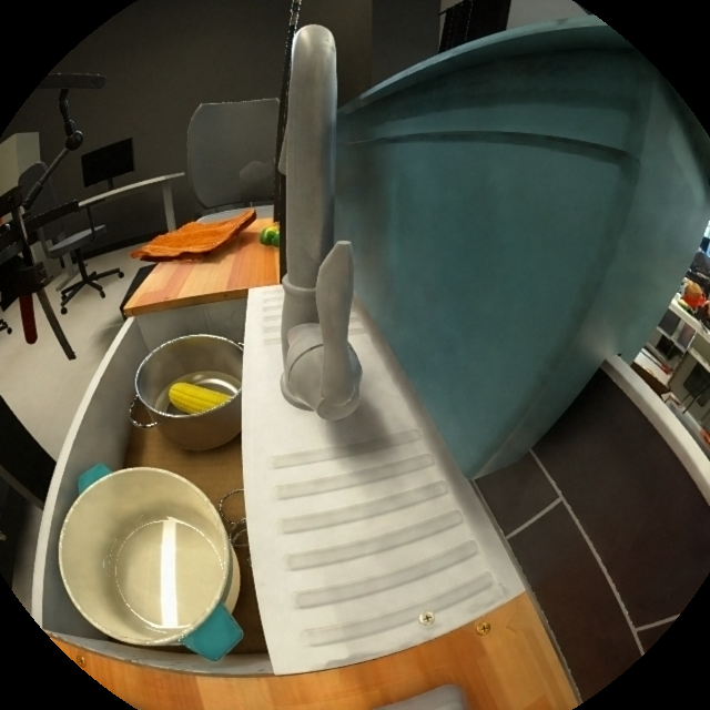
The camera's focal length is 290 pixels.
Tell me how far into the scene the faucet spout at pixel 305,180 sits, measured from the camera. Measure in cm. Answer: Approximately 10.2 centimetres.
Depth-wise, which is further back, the orange towel at pixel 205,241 or the spot at 320,192? Answer: The orange towel at pixel 205,241.
Which one's further back, the spot at 38,428 or the spot at 350,648? Answer: The spot at 38,428.
The spot at 165,272 nearer to the lens than the spot at 498,611? Answer: No.
